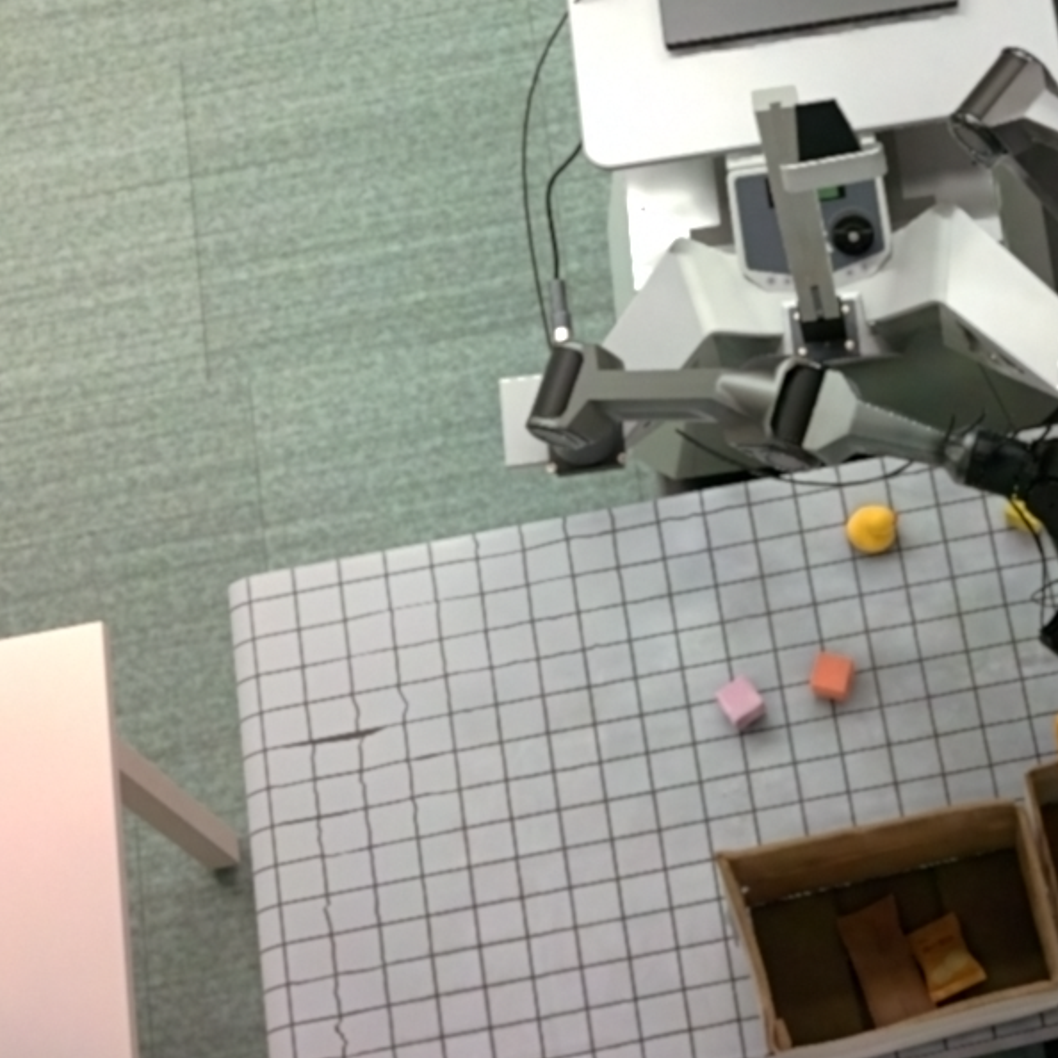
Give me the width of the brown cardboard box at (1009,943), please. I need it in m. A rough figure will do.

0.3 m

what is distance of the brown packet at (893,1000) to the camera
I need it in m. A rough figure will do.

2.8 m

